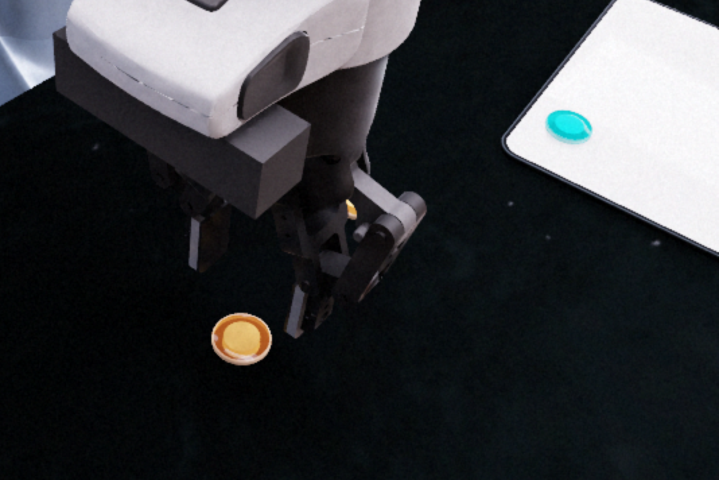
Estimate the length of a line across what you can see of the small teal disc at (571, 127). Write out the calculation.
Physical span ≈ 3.0 cm
Endpoints: (545, 119), (591, 134)
Span in the image = √((591 − 545)² + (134 − 119)²) = 48 px
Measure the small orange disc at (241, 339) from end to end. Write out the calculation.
Physical span ≈ 3.0 cm
Endpoints: (211, 339), (271, 339)
Span in the image = 271 − 211 = 60 px
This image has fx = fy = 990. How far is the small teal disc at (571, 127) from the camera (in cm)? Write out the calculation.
Distance from the camera = focal length × physical span ÷ span in the image = 990 × 3.0 ÷ 48 = 61.9 cm
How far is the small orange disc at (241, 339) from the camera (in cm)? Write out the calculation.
Distance from the camera = focal length × physical span ÷ span in the image = 990 × 3.0 ÷ 60 = 49.5 cm
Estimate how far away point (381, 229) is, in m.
0.383
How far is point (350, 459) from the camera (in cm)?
45.5
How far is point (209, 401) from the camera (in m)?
0.470
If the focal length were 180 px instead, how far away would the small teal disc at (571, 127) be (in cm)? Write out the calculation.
Distance from the camera = focal length × physical span ÷ span in the image = 180 × 3.0 ÷ 48 = 11.2 cm
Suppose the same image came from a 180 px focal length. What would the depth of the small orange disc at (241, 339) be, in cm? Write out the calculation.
Distance from the camera = focal length × physical span ÷ span in the image = 180 × 3.0 ÷ 60 = 9.0 cm
